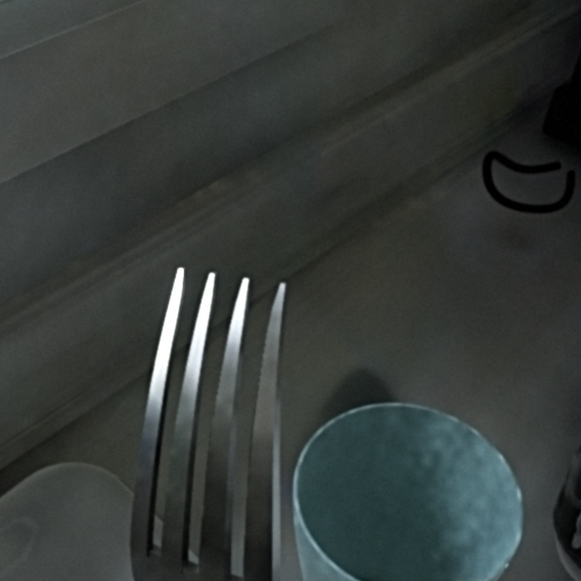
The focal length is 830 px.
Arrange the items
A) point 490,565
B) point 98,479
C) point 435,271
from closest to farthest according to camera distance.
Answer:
point 490,565
point 98,479
point 435,271

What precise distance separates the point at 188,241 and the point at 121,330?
6.9 cm

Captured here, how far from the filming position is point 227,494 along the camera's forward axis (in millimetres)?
122

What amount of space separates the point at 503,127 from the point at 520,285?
200 mm

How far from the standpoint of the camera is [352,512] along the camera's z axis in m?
0.39

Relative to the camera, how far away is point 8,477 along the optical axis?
0.47 m

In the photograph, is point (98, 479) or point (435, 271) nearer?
point (98, 479)

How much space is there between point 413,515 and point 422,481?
24 mm

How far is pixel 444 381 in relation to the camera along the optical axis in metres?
0.53

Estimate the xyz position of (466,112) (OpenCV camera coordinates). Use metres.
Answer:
(0.144, -0.145, 0.699)

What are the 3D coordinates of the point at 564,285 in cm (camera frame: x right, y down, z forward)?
(19.4, -0.3, 60.2)

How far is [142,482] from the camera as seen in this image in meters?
0.13

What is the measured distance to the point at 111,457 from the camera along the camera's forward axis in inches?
18.84

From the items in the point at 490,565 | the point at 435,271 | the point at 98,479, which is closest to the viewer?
the point at 490,565

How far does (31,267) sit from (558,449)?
12.79 inches

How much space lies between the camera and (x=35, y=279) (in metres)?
0.46

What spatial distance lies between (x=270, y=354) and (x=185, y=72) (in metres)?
0.35

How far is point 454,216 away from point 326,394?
0.684ft

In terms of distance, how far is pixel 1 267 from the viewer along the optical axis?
1.444 ft

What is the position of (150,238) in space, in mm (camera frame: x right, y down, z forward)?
(-84, -31, 497)

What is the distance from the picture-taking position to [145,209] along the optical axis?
1.649ft
